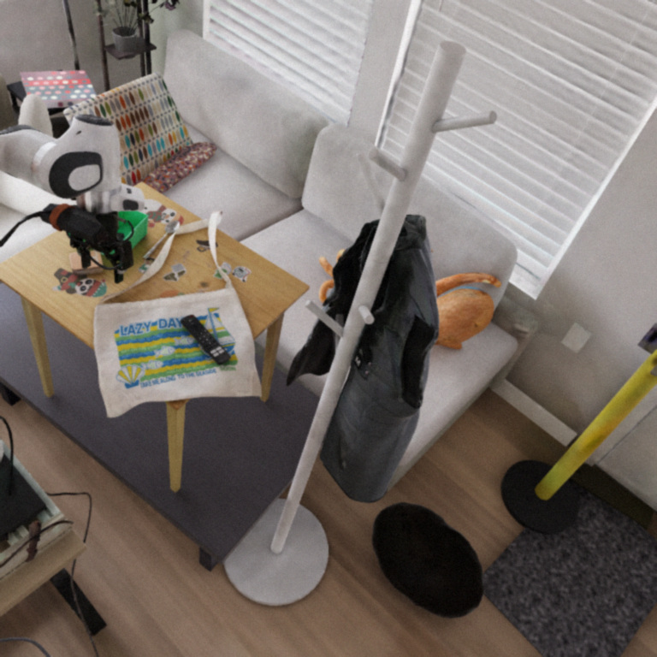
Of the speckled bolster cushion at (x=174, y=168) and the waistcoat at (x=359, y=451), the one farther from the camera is the speckled bolster cushion.
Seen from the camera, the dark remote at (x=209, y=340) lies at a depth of 1.43 m.
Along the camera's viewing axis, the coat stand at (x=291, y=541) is 2.13 m out.
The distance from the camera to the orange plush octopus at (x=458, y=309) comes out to 2.00 m.
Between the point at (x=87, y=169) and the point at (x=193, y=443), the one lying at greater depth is the point at (x=193, y=443).
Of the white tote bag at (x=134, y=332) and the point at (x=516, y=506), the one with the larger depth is the point at (x=516, y=506).
